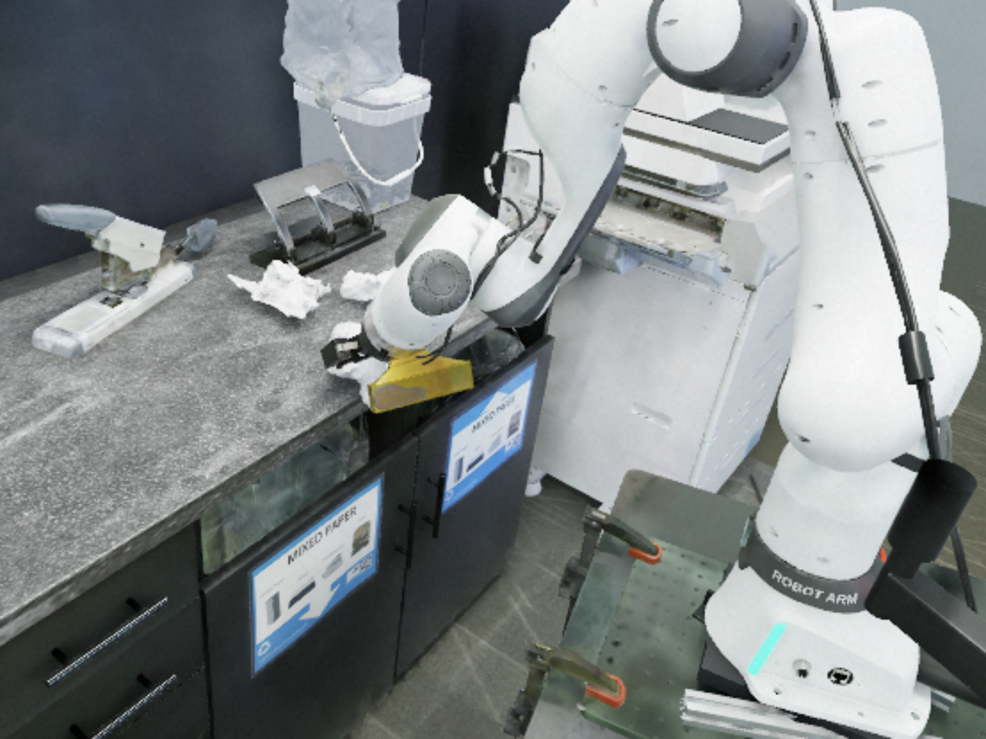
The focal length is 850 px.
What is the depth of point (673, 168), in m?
1.821
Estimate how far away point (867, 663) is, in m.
0.812
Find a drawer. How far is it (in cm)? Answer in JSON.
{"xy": [77, 720], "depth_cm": 101.0}
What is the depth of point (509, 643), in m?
1.930
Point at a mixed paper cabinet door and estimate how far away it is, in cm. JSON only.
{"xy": [287, 608], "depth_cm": 129.3}
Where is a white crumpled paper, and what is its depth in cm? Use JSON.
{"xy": [294, 289], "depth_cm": 135.7}
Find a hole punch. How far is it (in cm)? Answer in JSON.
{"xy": [308, 246], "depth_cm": 154.5}
